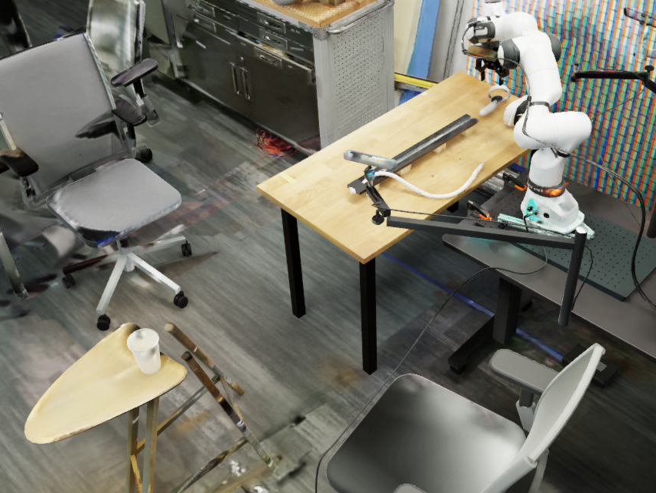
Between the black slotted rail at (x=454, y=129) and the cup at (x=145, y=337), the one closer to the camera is the cup.
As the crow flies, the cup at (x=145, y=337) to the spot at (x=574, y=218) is 1.50 m.
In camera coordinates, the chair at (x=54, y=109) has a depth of 3.58 m.
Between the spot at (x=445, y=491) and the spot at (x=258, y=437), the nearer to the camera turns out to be the spot at (x=445, y=491).
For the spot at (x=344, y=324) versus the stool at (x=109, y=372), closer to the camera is the stool at (x=109, y=372).
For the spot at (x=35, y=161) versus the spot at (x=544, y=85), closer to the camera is the spot at (x=544, y=85).
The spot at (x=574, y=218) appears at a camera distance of 2.87 m.
